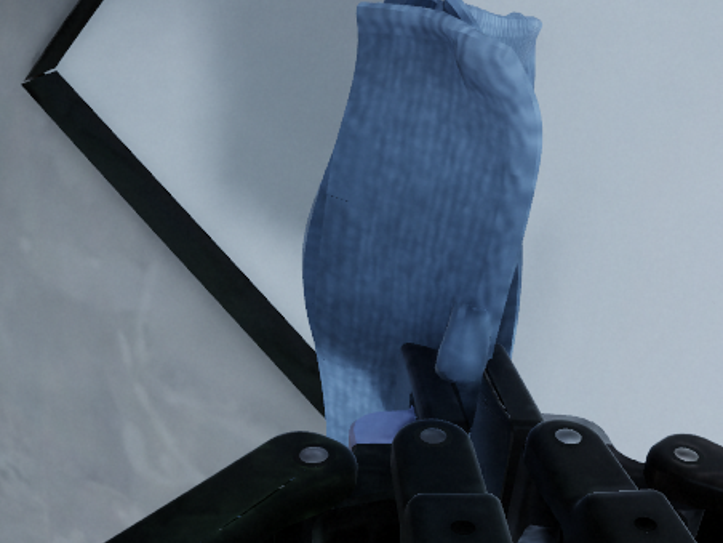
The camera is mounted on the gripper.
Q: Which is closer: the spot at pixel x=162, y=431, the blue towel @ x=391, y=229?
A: blue towel @ x=391, y=229
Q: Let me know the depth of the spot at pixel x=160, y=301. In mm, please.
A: 418
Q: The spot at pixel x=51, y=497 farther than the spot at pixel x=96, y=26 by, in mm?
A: 118
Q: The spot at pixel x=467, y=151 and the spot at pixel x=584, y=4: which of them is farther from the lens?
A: spot at pixel x=584, y=4
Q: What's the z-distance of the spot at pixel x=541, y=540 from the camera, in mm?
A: 120
